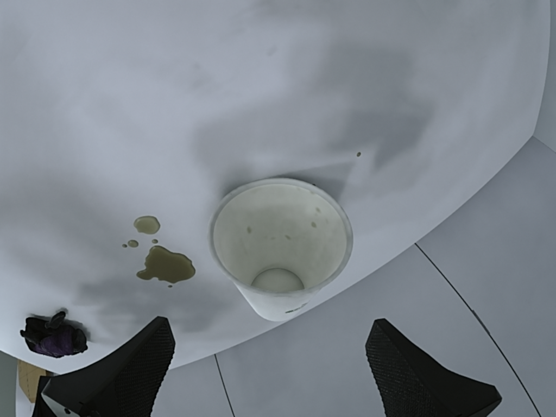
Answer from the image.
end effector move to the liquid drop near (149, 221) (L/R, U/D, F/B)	Left: 8.9 centimetres; up: 3.5 centimetres; forward: 6.4 centimetres.
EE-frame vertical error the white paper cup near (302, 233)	Up: 1.2 centimetres.
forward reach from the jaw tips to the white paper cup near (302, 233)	10.0 centimetres.
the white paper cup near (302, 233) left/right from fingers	Right: 2.4 centimetres.
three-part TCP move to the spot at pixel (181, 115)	Left: 5.1 centimetres; up: 10.5 centimetres; forward: 4.9 centimetres.
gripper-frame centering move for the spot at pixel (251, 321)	Left: 3.4 centimetres; down: 15.6 centimetres.
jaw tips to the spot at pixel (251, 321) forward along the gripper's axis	17.2 centimetres.
